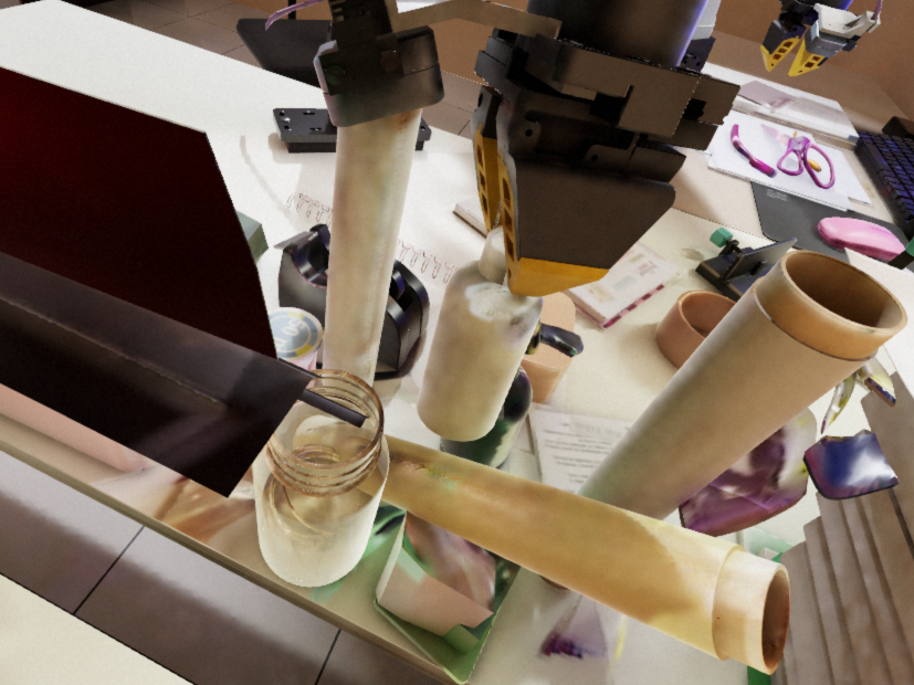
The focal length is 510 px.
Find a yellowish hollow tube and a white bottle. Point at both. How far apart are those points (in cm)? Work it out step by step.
Yellowish hollow tube: at (525, 519), depth ≈ 20.2 cm
White bottle: at (479, 379), depth ≈ 24.0 cm
Gap across the image ≈ 5.1 cm
Depth gap = 24.0 - 20.2 = 3.8 cm
Total distance = √(gap across the image² + depth gap²) = √(5.1² + 3.8²) = 6.4 cm
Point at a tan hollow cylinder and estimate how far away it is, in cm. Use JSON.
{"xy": [779, 355], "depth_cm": 16.7}
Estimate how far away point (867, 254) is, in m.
0.701
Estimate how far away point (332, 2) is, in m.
0.151
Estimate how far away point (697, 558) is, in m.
0.160
